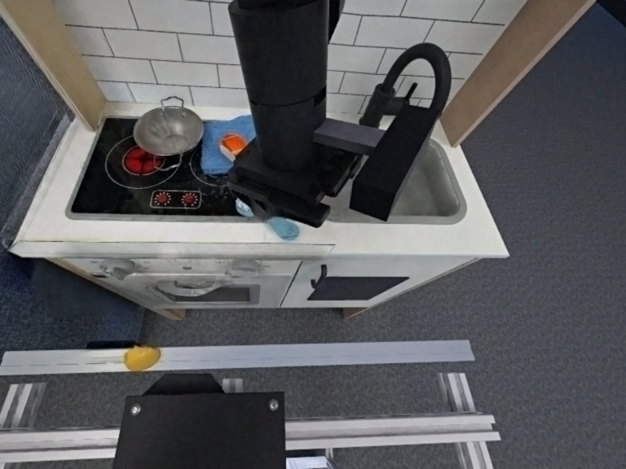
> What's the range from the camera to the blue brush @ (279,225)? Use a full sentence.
Judging by eye, the blue brush @ (279,225) is 345 millimeters from the camera.
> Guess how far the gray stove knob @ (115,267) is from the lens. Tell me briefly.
The depth at the gray stove knob @ (115,267) is 315 millimeters.
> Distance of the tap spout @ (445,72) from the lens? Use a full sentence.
The distance between the camera and the tap spout @ (445,72) comes out to 333 millimeters.
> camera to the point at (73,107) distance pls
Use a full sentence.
In this image, the depth of the point at (73,107) is roughly 314 millimeters.
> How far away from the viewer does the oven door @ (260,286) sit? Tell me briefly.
The oven door @ (260,286) sits 491 millimeters from the camera.
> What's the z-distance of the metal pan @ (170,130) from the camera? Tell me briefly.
The metal pan @ (170,130) sits 374 millimeters from the camera.
